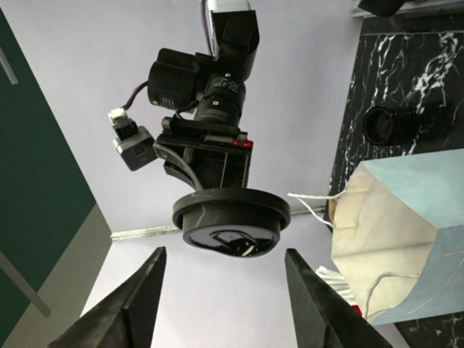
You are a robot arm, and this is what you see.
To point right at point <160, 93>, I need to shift 87 mm left and 135 mm up.
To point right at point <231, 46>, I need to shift 4 mm right and 190 mm up.
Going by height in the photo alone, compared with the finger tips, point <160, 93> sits higher.
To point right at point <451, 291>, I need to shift 258 mm right and 91 mm down.
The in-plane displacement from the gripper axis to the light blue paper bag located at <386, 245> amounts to 288 mm right and 122 mm down.
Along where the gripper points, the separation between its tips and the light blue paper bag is 224 mm.
